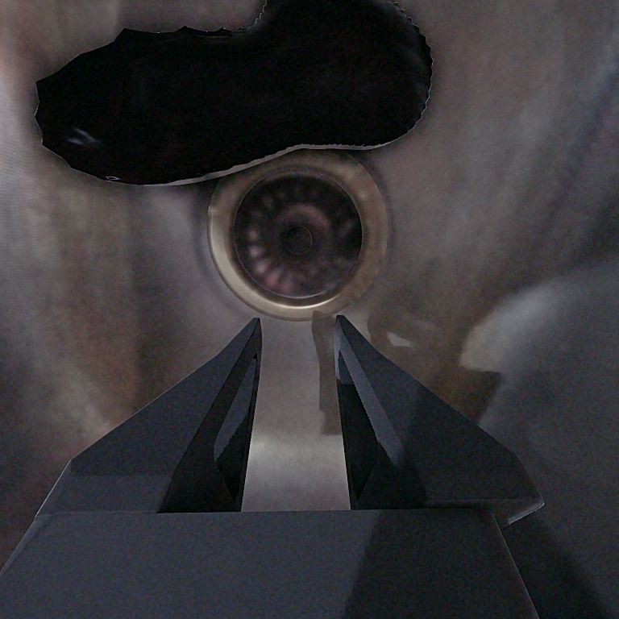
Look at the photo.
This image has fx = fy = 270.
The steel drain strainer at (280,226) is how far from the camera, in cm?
16.8 cm
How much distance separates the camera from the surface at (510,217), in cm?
15.0 cm
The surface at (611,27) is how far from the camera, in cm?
11.5 cm
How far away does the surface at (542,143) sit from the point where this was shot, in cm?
13.6 cm
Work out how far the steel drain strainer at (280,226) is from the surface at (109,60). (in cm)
9.8 cm
